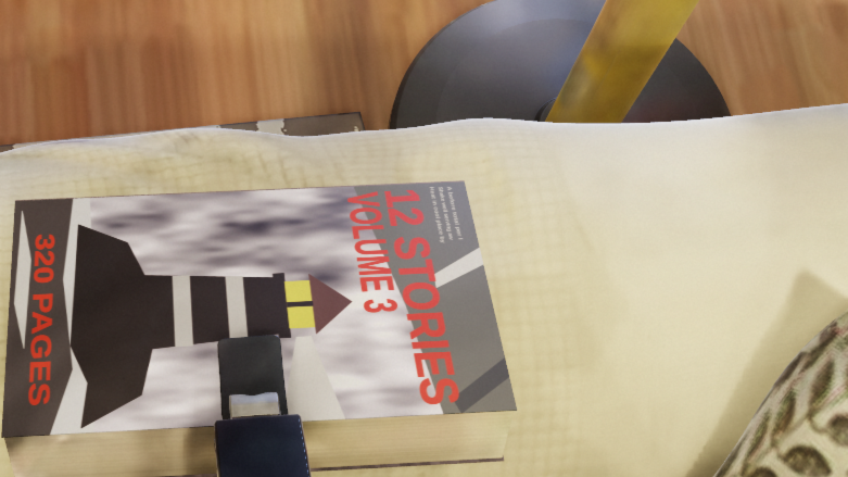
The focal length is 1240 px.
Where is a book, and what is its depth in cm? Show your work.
Pixel: (404, 298)
Edges: (6, 344), (496, 318)
Size in pixels = sqrt((496 - 6)^2 + (344 - 318)^2) = 491 px
Physical size: about 17.1 cm
Depth = focal length * physical size / size in pixels = 1240 * 17.1 / 491 = 43.2 cm
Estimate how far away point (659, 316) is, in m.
0.54
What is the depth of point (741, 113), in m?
1.32
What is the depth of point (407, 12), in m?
1.34
